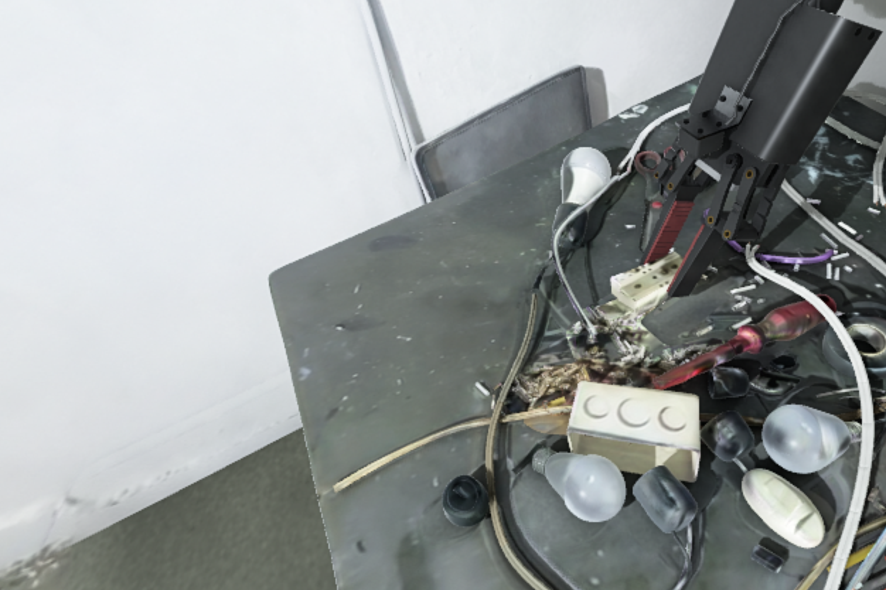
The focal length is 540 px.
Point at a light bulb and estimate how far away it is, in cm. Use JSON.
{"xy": [793, 447], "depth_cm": 41.1}
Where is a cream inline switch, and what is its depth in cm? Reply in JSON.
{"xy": [777, 494], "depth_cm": 40.1}
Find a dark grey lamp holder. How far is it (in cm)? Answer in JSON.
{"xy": [661, 490], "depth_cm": 41.2}
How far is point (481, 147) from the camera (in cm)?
114.4
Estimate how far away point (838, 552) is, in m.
0.384
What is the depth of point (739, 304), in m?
0.555
